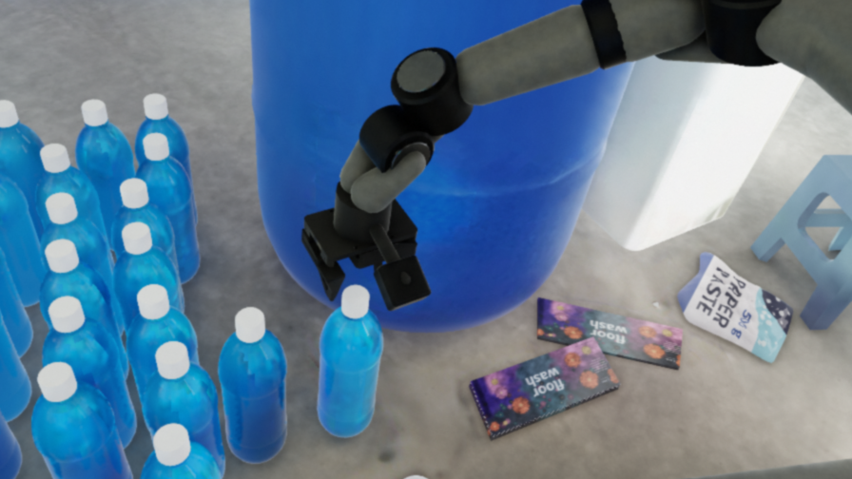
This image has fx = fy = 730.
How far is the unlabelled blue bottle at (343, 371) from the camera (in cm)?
89.1
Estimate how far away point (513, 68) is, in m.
0.630
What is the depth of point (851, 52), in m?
0.480
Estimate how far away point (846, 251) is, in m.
1.161
